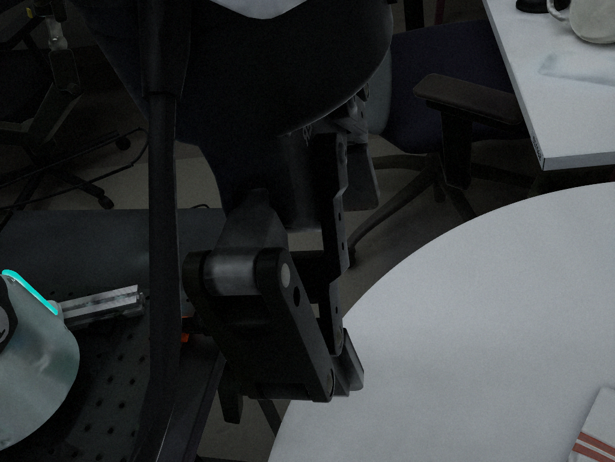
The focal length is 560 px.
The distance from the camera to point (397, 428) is fifty-seven centimetres.
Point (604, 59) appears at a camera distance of ninety-three centimetres.
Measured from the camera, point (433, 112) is one hundred thirty centimetres away.
